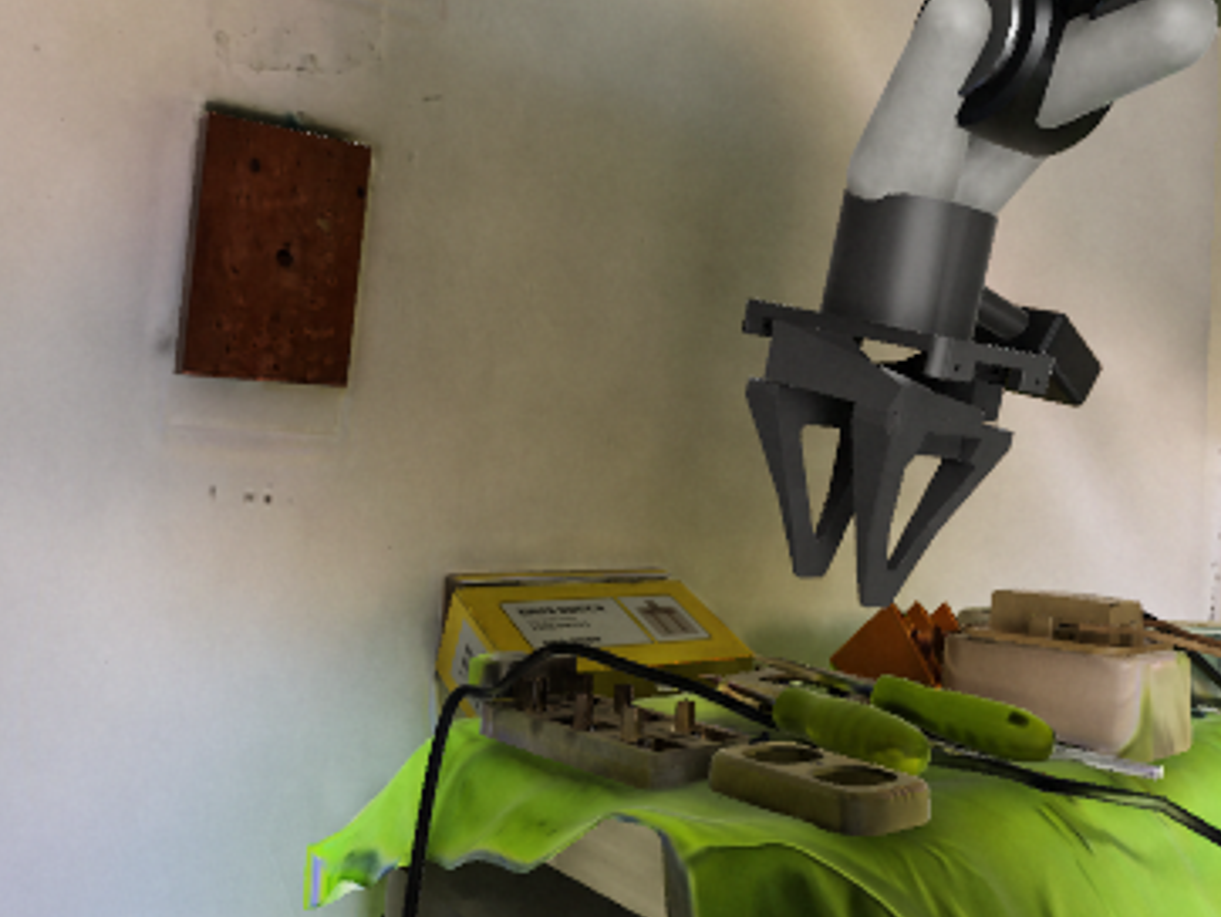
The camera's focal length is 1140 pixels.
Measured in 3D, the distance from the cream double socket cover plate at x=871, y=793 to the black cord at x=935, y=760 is 11.2 centimetres.
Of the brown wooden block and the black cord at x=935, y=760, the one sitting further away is the brown wooden block.
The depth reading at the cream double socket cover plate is 39.5 centimetres.
